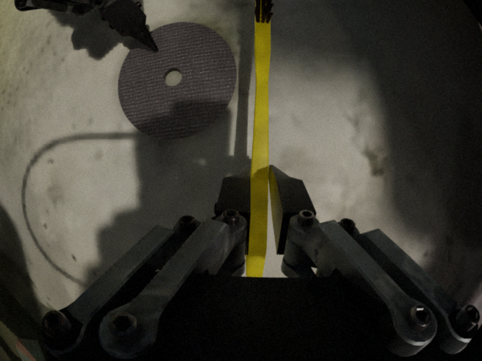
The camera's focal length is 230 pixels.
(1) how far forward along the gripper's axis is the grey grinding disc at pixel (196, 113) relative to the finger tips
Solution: 0.054 m
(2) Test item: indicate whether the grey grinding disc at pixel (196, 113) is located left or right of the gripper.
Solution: left
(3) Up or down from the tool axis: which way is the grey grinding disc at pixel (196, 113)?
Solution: up
